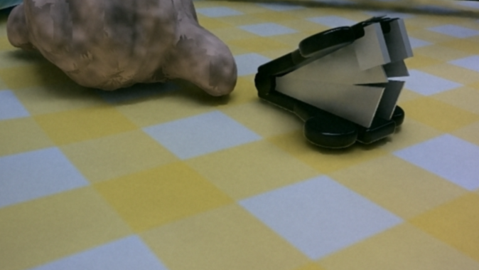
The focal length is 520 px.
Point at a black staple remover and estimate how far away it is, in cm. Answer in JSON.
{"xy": [350, 80], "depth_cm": 16.4}
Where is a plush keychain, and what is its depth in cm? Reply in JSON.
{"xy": [138, 18], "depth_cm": 18.3}
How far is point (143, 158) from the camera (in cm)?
15.0
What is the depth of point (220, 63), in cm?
18.6
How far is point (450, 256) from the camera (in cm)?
11.5
